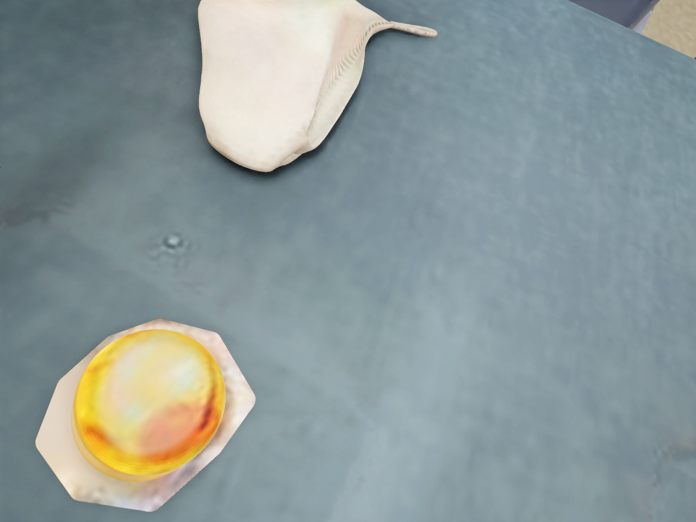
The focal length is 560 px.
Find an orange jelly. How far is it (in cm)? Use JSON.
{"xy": [187, 398], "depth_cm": 25.1}
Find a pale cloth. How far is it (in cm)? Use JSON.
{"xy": [272, 82], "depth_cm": 34.1}
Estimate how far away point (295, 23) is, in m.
0.356
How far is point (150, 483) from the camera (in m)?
0.269
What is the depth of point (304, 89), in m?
0.340
